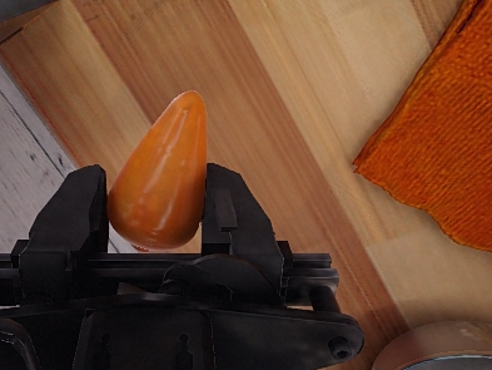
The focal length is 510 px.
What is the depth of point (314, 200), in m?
0.24
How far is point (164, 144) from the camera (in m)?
0.16
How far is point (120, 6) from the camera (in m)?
0.22
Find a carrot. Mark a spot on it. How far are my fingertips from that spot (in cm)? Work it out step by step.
Where the fingertips would meet: pixel (155, 199), depth ≈ 17.6 cm
Carrot: pixel (145, 212), depth ≈ 15.9 cm
Ahead = object depth − fingertip depth = 15.9 − 17.6 = -1.7 cm
Right of the fingertips ≈ -0.3 cm
Down from the fingertips ≈ 0.3 cm
Total distance = √(ahead² + right² + down²) = √((-1.7)² + (-0.3)² + 0.3²) = 1.8 cm
